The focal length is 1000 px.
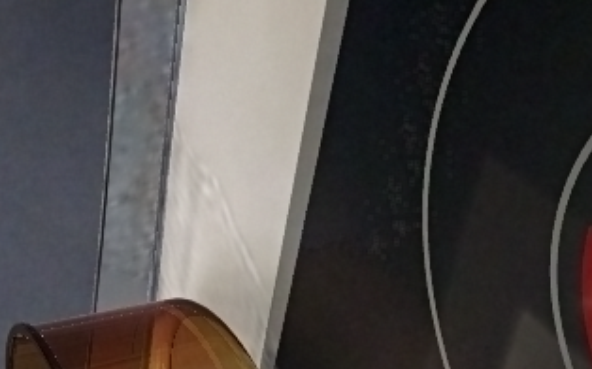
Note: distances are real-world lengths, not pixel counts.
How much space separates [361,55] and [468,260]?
35 mm

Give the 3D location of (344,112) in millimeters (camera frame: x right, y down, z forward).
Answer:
(7, -12, 160)

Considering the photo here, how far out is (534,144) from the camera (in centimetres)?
12.9

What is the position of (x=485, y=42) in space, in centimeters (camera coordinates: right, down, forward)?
(2.4, -1.8, 13.2)

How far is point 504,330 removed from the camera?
0.140m

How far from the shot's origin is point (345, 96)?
0.521 ft

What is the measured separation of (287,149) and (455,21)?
5.5cm

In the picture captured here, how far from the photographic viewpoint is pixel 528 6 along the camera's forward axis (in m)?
0.125

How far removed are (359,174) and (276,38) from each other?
3.4 centimetres

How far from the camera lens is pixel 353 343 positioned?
171 millimetres

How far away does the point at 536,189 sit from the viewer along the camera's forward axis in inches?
5.12

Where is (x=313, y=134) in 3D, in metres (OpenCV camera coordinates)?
(0.003, -0.008, 0.168)

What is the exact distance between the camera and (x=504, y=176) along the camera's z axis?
0.134m

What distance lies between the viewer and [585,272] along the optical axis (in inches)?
4.97

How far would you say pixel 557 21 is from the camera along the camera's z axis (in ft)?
0.400
